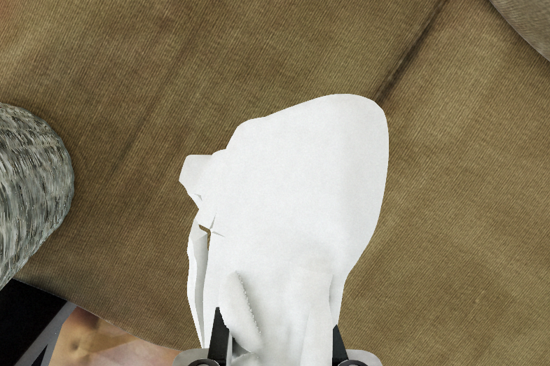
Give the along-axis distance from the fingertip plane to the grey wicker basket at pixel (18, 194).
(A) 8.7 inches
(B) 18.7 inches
A
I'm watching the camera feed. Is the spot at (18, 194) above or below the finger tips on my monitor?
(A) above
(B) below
A
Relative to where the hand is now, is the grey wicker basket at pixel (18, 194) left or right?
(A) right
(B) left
B
